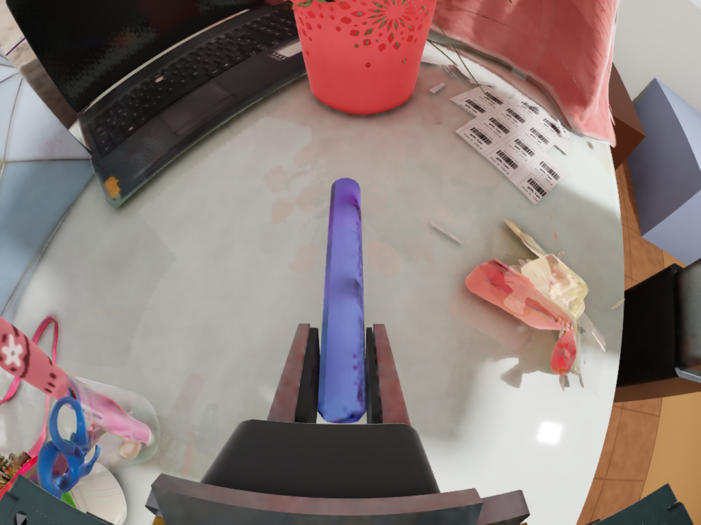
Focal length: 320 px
<question>From where this photo was taken, how far away is the clear cup at (118, 407)? In cm, please.</question>
<answer>15.5</answer>
<question>what is distance between the surface at (578, 46) and the clear cup at (118, 407)
In cm, please.</question>
<answer>57.5</answer>
<question>Next: the blue handled scissors at (75, 469) or the white barcode label sheet at (530, 138), which is closer to the camera?</question>
<answer>blue handled scissors</answer>
<question>How much farther from the viewer is the surface at (398, 97) than the surface at (350, 317)? In cm, please.</question>
<answer>19.0</answer>
<question>Work out which of the black laptop at (185, 89) and the surface at (140, 171) is closer to the camera.</question>
<answer>surface at (140, 171)</answer>
<question>what depth is the surface at (87, 18) at
In cm, please.</question>
<answer>23.8</answer>
<question>So how far away from us is the surface at (578, 46) in this picture? In cm, please.</question>
<answer>25.9</answer>
<question>For this image, determine the depth of the surface at (630, 327). In cm, please.</question>
<answer>29.8</answer>
